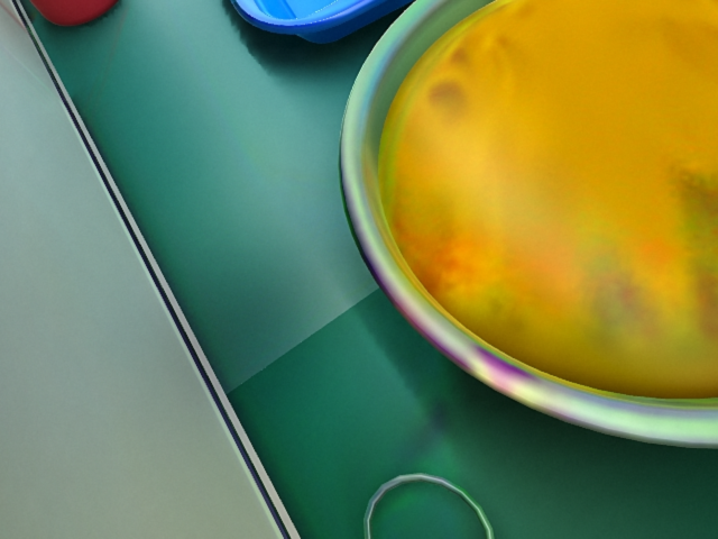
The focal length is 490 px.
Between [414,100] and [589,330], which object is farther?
[414,100]

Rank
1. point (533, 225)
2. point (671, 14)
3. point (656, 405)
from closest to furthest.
point (656, 405) → point (533, 225) → point (671, 14)

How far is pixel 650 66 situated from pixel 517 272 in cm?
8.4

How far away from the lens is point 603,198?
15.4 cm

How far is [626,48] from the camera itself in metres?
0.17

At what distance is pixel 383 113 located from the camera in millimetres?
194

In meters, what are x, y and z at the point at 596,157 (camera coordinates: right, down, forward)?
(0.075, -0.035, 0.159)

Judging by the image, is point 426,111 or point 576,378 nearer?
point 576,378

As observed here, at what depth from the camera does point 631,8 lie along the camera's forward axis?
0.18m

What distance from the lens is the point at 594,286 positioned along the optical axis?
14.8 centimetres

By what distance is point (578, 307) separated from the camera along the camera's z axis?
14.9 cm

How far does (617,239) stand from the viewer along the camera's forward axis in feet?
0.49

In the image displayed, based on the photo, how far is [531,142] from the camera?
16.5 cm

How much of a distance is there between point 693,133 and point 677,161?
12 mm

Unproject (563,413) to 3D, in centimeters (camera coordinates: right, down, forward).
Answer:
(5.5, 3.9, 13.5)

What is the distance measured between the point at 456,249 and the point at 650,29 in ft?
0.34

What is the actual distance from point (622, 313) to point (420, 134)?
9.0 centimetres

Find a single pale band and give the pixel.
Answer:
(481, 519)
